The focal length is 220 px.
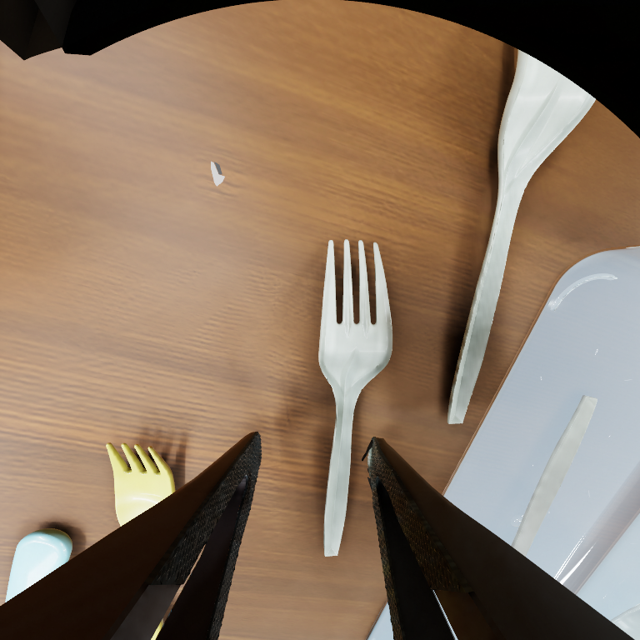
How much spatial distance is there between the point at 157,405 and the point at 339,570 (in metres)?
0.143

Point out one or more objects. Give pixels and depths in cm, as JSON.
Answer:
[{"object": "white fork", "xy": [348, 355], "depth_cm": 8.0}, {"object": "yellow fork", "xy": [142, 482], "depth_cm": 10.2}]

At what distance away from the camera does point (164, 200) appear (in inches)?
3.13

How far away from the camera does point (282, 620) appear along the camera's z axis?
0.456ft

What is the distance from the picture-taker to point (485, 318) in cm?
9.4

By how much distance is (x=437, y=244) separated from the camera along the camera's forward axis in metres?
0.091

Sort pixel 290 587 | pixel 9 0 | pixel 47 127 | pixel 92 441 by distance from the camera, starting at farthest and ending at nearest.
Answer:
pixel 290 587 > pixel 92 441 > pixel 47 127 > pixel 9 0

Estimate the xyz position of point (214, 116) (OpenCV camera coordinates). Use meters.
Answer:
(-0.035, -0.069, 0.075)

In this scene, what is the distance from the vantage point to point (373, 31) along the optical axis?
7.3 cm

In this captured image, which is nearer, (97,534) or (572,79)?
(572,79)

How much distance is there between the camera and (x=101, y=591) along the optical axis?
3.0 cm

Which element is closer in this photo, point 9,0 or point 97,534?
point 9,0

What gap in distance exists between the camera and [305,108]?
7.6 cm

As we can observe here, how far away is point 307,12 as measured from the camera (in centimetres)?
7.0

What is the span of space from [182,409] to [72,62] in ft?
0.408

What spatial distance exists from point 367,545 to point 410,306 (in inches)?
5.56

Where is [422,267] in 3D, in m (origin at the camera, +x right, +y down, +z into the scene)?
(0.043, -0.022, 0.093)

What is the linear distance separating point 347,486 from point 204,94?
0.167 m
